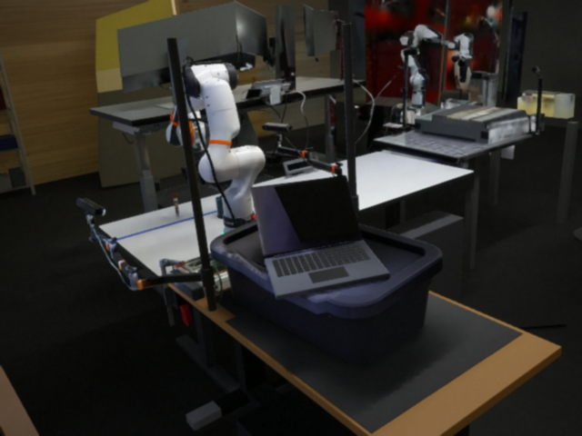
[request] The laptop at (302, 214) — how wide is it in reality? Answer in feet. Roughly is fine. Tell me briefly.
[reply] About 1 ft, judging by the image.
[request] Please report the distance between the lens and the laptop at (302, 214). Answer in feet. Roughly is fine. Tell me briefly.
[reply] It's roughly 5 ft from the lens.
